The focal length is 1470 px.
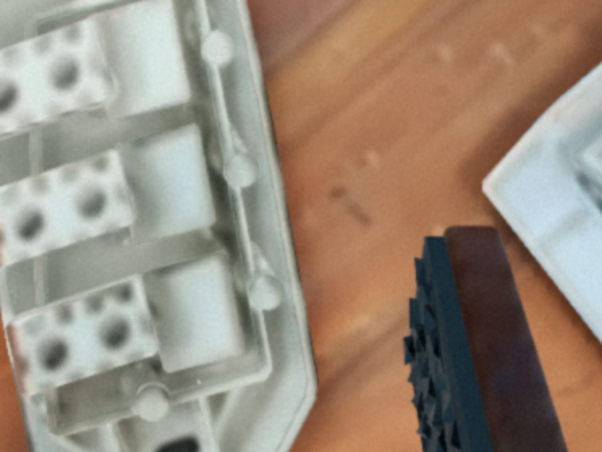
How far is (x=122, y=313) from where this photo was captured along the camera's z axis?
22.4 cm

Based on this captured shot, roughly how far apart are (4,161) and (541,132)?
0.090 m

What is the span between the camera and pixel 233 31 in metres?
0.243

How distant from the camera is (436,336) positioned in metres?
0.151

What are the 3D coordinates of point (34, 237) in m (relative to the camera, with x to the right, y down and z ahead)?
(-0.041, 0.002, 0.222)

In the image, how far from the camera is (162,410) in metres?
0.235

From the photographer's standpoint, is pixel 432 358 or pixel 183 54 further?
pixel 183 54

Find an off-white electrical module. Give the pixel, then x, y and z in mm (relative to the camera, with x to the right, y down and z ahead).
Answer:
(120, 413), at (-29, 30, 236)

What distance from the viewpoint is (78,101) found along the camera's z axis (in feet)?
0.728

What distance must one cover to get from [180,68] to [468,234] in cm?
8.4

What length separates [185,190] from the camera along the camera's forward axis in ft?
0.756

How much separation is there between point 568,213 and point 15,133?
3.67 inches

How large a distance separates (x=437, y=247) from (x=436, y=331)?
0.011 meters

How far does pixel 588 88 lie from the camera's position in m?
0.251

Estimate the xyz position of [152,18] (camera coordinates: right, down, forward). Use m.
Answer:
(-0.023, -0.033, 0.229)

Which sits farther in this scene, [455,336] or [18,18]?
[18,18]

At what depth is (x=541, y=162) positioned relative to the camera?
251 mm
